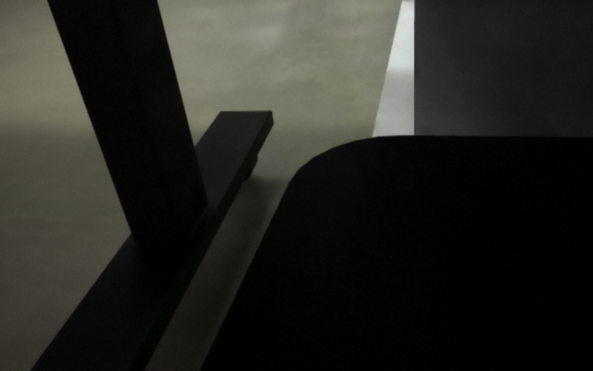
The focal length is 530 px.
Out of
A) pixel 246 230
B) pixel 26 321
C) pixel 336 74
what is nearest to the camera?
pixel 26 321

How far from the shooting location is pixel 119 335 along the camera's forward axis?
19.05 inches

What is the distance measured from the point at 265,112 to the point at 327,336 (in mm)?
748

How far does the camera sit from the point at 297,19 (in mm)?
1695

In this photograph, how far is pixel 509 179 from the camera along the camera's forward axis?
164mm

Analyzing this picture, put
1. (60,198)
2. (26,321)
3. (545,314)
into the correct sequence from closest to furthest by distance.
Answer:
(545,314)
(26,321)
(60,198)

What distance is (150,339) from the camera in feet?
1.596

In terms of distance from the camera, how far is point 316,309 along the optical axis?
12.8 cm

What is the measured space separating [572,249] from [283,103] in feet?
3.378

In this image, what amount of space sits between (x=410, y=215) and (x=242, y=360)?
0.216 feet

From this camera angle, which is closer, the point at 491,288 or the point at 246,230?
the point at 491,288

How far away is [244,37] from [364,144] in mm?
1472

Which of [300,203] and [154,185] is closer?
[300,203]

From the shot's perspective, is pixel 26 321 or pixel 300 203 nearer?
pixel 300 203

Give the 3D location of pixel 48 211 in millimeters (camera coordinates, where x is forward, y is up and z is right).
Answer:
(881, -42, -411)

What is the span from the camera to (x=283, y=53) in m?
1.425

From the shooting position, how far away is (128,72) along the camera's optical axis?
477 millimetres

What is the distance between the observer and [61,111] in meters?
1.253

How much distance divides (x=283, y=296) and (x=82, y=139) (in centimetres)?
107.5

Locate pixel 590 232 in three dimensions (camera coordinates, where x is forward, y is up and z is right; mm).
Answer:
(140, -12, 77)

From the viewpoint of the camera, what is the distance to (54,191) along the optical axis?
0.934 metres

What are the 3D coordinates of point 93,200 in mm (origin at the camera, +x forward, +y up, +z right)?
(892, -26, -341)

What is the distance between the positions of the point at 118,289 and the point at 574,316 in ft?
1.606
